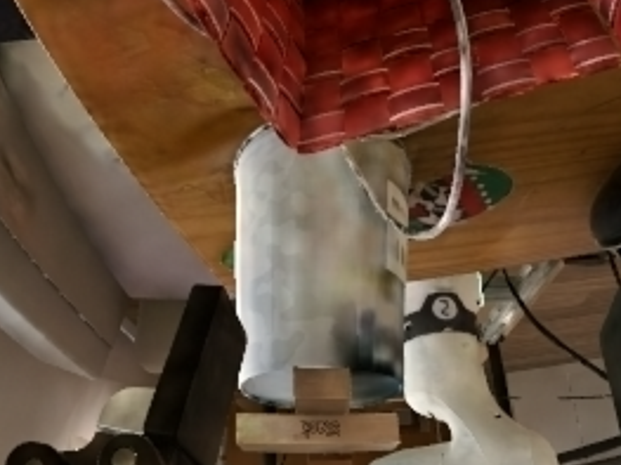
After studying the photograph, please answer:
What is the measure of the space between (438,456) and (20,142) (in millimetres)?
1113

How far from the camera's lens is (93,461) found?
0.284 feet

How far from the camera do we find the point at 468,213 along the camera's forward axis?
364 mm

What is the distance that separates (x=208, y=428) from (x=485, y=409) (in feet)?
1.847

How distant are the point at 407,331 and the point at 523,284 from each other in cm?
34.4

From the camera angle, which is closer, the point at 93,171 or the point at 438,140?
the point at 438,140

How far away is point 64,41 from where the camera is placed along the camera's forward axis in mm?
245

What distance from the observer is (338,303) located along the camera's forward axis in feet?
0.759

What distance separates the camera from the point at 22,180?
3.770ft

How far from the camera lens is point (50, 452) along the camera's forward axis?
0.083m

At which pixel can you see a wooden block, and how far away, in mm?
[301,430], 228 mm

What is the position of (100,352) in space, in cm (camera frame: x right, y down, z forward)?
(-74.1, 42.1, 167.5)

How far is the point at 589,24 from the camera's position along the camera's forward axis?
151mm

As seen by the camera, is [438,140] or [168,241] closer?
[438,140]

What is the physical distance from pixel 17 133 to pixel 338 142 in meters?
1.177

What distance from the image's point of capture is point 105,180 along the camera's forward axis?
1.272 metres

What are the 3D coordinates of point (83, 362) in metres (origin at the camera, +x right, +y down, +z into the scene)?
(-0.759, 0.430, 1.568)

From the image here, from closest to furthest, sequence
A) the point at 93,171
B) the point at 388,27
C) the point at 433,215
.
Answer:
the point at 388,27
the point at 433,215
the point at 93,171
